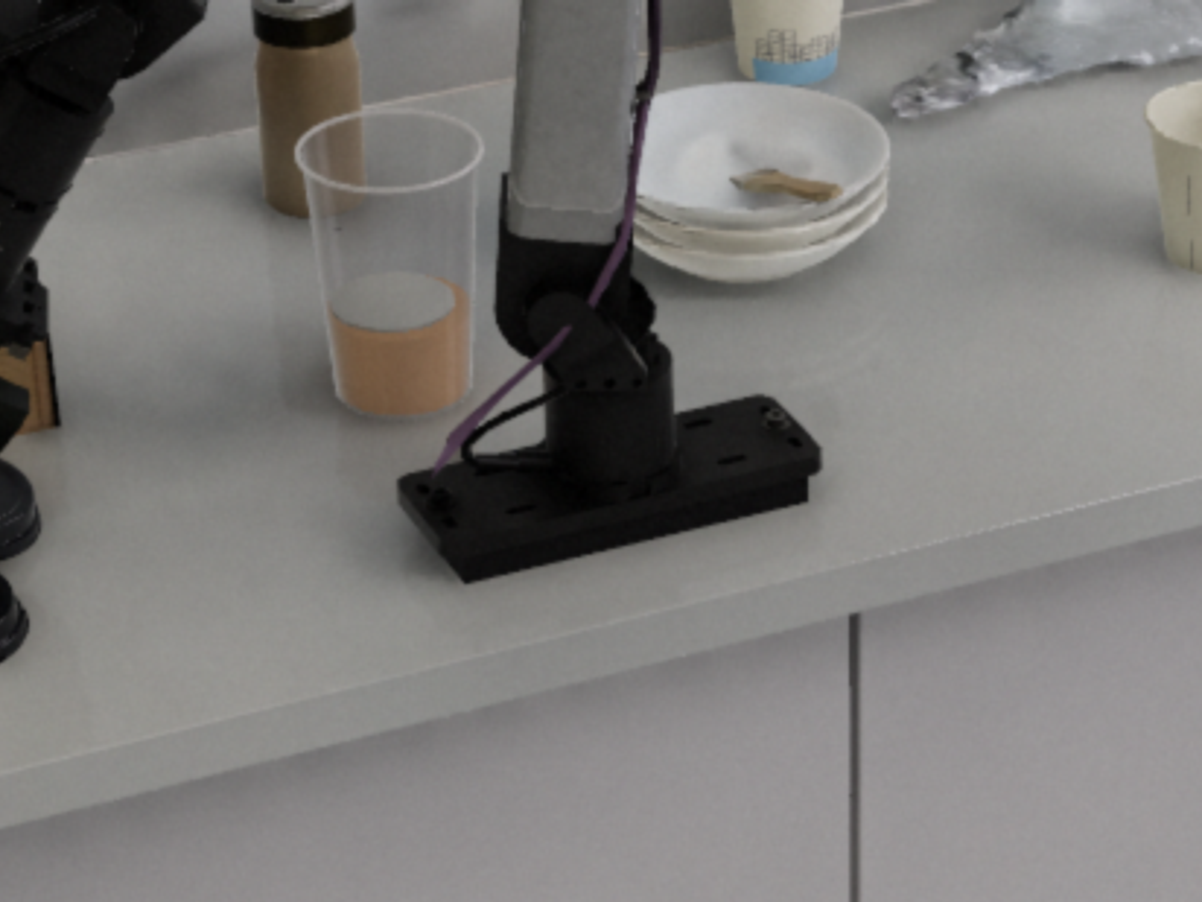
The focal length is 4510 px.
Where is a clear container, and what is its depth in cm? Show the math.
Position in the image: (371, 217)
Opposite edges: (389, 108), (389, 419)
Apparent size = 419 - 108 = 311 px
True size ~ 15.6 cm
Depth = focal length * true size / apparent size = 4510 * 15.6 / 311 = 226.2 cm
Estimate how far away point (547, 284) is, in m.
2.087
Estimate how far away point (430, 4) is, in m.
2.564
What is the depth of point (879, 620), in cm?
231.4
